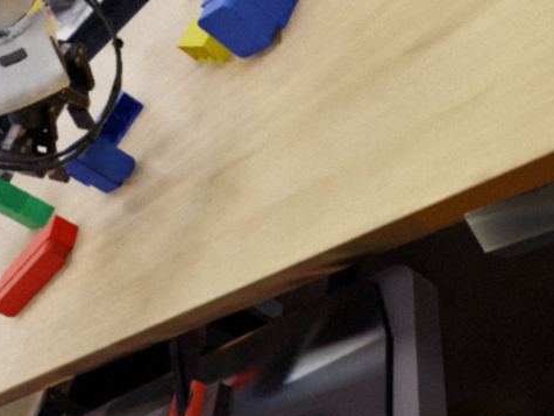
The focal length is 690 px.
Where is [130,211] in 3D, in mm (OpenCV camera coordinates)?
(-149, 3, 717)

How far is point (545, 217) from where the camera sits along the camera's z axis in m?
0.328

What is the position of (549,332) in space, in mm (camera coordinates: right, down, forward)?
(472, 214, 1187)

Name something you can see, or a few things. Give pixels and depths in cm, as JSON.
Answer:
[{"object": "red toy brick", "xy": [35, 258], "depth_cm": 79.6}, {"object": "large blue toy brick", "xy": [246, 7], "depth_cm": 62.0}]

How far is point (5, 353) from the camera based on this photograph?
0.805m

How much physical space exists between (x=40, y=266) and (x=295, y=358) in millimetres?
404

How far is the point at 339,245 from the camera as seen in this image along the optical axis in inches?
15.69

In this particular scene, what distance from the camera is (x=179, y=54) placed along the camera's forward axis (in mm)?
891

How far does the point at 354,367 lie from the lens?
1.483ft

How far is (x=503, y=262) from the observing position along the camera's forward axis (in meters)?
1.347

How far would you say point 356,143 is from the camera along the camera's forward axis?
43.7 cm

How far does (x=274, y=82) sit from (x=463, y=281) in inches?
36.65

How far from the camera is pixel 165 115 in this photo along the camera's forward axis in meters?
0.797

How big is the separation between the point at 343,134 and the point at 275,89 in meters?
0.148
